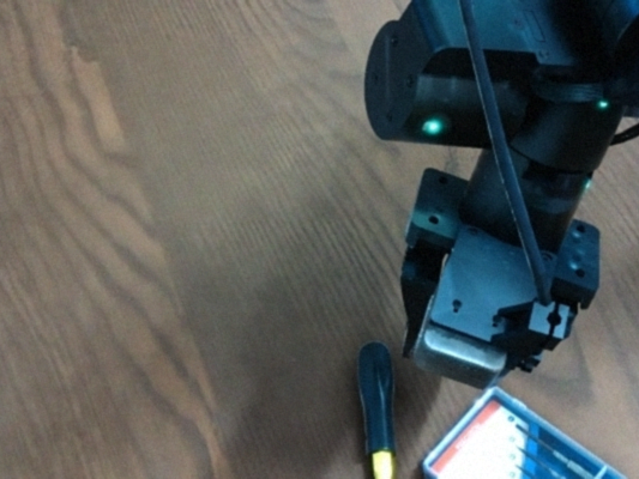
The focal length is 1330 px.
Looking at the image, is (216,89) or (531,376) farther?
(216,89)

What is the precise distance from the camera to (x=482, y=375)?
63.8cm

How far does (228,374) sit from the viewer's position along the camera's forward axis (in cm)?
85.2

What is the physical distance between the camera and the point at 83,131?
3.221 ft

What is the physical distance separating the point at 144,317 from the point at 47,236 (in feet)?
0.34

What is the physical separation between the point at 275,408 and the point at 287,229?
13.9 centimetres

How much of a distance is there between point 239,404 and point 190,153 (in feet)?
0.69

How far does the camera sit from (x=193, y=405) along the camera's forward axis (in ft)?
2.76

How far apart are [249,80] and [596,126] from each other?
1.343 ft

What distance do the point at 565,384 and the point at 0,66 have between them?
19.64 inches

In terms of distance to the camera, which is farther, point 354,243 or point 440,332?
point 354,243

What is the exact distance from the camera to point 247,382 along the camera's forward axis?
847 mm

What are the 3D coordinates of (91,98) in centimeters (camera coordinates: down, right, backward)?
(-10.6, -17.1, -99.9)

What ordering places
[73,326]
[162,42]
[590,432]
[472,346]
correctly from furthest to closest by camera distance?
[162,42] > [73,326] > [590,432] > [472,346]

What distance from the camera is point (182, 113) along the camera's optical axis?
984 mm

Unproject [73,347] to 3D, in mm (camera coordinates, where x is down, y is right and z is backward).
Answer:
(71, -161, -874)

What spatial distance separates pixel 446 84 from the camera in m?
0.60

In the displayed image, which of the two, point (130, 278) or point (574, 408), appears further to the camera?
point (130, 278)

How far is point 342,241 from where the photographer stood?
0.90 metres

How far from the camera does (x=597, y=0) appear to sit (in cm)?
59.1

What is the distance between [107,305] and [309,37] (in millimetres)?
271

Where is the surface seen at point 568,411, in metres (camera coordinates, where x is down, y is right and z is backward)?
(0.106, 0.153, -0.816)

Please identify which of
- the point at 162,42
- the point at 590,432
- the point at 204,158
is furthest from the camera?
the point at 162,42
